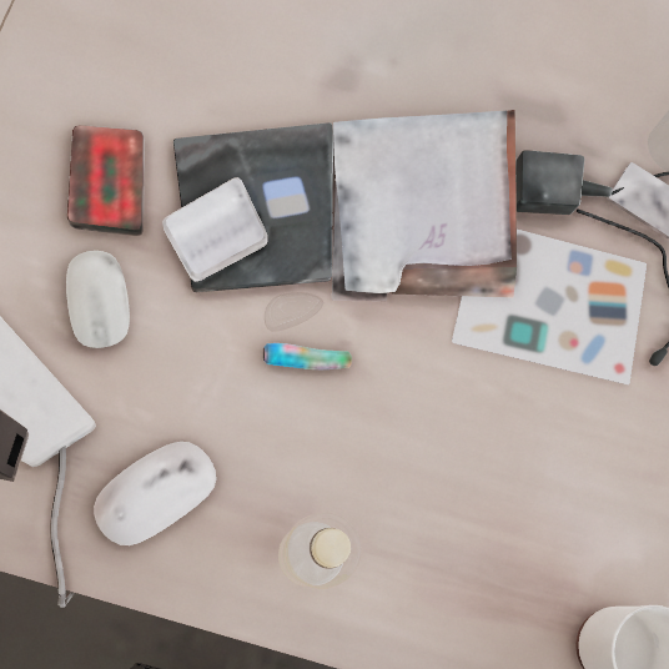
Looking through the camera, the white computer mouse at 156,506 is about 87.1 centimeters away.
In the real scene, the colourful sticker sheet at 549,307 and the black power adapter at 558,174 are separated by 15.2 centimeters, point to point.
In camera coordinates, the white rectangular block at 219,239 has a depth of 95.0 centimeters.
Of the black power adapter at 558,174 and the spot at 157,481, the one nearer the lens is the spot at 157,481.
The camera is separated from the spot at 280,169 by 99.9 centimeters.
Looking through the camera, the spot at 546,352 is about 98.9 centimeters away.
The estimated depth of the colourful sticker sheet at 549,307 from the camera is 100.3 centimeters.
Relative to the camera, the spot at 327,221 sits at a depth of 99.0 centimeters.
